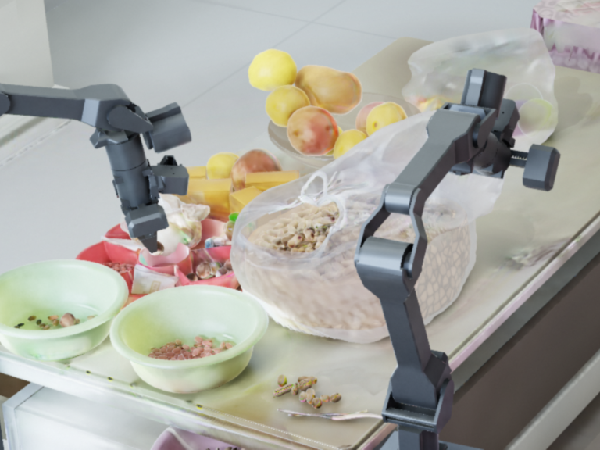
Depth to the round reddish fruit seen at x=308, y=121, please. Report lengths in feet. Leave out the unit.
12.5

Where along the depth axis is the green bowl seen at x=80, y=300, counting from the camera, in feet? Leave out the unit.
11.8

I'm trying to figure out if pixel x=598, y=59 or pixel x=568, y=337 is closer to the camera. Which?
pixel x=568, y=337

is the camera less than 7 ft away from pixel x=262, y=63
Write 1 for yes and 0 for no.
0

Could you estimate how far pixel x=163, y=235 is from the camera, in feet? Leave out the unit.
12.0

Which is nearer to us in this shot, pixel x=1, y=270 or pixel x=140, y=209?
pixel x=140, y=209

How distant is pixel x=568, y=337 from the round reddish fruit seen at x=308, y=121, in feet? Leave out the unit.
1.9

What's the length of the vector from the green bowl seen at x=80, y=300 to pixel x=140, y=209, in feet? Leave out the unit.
0.8

